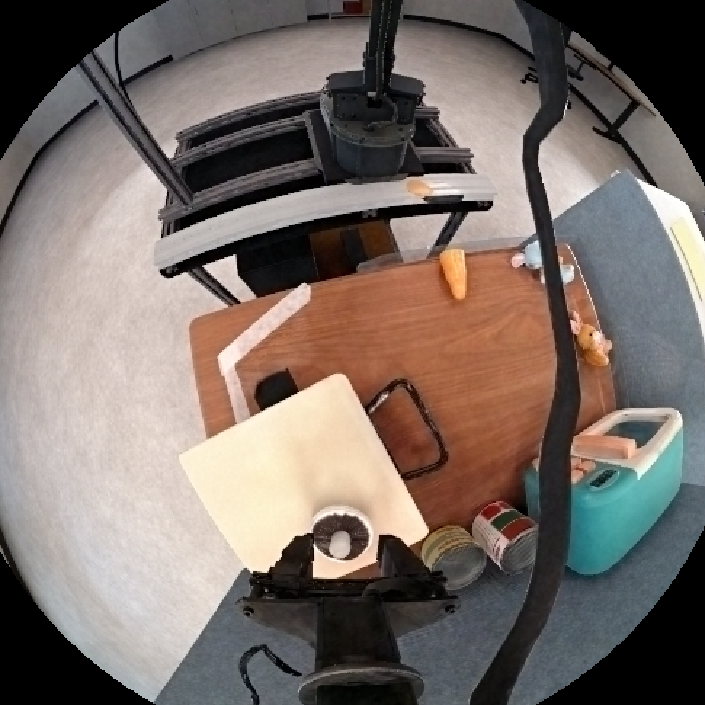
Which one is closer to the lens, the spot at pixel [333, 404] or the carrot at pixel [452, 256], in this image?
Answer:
the spot at pixel [333, 404]
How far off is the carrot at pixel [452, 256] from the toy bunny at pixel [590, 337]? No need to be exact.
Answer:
24 cm
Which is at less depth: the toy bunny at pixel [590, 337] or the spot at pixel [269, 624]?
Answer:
the spot at pixel [269, 624]
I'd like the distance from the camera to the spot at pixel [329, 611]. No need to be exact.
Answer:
7 cm
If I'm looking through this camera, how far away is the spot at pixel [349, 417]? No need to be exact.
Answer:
19 cm
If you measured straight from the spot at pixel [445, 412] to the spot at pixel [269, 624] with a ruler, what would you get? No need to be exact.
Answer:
26 cm
